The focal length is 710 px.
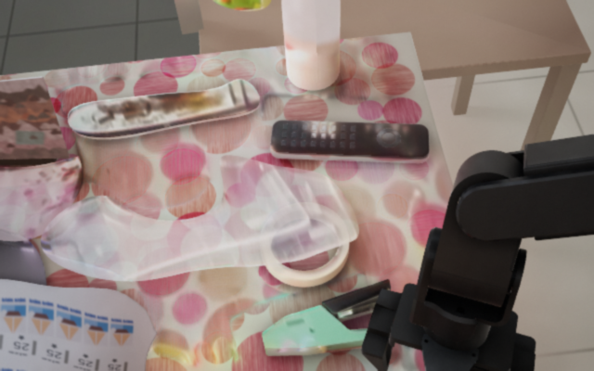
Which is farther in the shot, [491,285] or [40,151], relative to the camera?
[40,151]

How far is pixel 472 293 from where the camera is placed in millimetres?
541

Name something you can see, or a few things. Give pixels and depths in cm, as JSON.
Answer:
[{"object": "translucent plastic wrap", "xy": [282, 212], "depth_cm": 80.7}, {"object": "masking tape roll", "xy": [319, 279], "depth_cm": 76.5}, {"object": "black remote control", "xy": [294, 140], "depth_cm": 86.9}, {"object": "pale pink bottle", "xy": [303, 25], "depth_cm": 84.1}, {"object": "green stapler", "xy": [296, 335], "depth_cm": 72.0}]

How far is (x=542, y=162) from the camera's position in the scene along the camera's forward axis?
0.492 metres

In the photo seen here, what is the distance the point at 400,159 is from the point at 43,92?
42.4cm

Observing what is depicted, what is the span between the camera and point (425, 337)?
598 millimetres

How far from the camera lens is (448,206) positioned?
52.1 centimetres

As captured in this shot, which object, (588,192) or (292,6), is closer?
(588,192)

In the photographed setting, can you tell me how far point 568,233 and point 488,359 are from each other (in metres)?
0.150

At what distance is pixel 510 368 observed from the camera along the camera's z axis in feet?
1.991

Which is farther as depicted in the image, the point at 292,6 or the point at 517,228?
the point at 292,6

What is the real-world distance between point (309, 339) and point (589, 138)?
0.341 metres

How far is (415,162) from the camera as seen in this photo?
0.859 meters

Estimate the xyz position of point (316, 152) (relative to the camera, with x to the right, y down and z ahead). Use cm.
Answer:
(2.3, -4.0, 85.9)

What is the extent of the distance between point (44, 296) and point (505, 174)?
0.509 meters

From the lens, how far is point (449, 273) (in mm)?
538

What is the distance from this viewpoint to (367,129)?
0.875m

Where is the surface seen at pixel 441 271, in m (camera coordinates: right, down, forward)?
(0.110, 0.065, 0.539)
